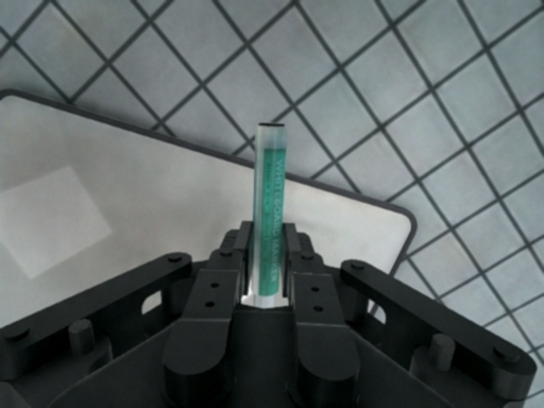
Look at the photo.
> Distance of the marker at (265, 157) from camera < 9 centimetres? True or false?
false
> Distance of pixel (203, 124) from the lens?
about 20 centimetres
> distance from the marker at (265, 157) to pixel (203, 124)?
about 8 centimetres
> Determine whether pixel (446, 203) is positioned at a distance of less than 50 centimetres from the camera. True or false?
true
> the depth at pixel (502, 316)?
about 25 centimetres
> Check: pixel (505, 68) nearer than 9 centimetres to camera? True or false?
false
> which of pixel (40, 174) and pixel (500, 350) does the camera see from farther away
pixel (40, 174)
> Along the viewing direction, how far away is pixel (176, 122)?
about 20 centimetres
